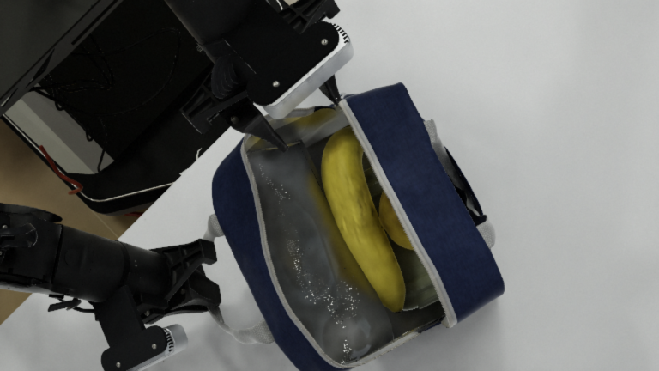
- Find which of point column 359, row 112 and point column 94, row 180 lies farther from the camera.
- Looks like point column 94, row 180.
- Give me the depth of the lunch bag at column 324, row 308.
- 78.7 cm, roughly.
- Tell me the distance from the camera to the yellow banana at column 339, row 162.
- Approximately 83.6 cm.
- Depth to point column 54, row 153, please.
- Point column 54, row 153 sits about 150.8 cm away.
